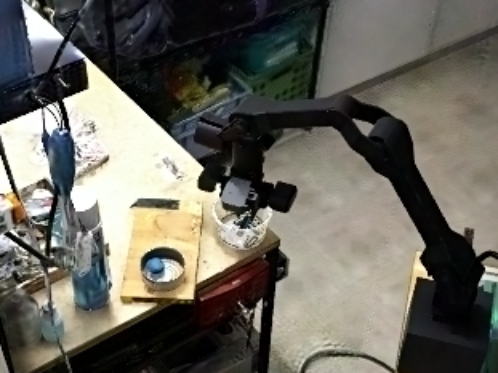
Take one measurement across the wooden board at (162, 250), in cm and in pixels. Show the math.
Real size ~ 13.9 cm
Endpoints: (128, 247), (198, 254)
Size in pixels = sqrt((198 - 128)**2 + (254 - 247)**2) = 70 px
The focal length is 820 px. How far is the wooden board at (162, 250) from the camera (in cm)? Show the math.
Distance from the camera = focal length * real size / size in pixels = 820 * 13.9 / 70 = 162.8 cm
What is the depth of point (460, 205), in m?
2.99
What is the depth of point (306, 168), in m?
3.17
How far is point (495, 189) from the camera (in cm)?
304.3
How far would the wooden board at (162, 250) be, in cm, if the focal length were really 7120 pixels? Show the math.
Distance from the camera = focal length * real size / size in pixels = 7120 * 13.9 / 70 = 1413.8 cm
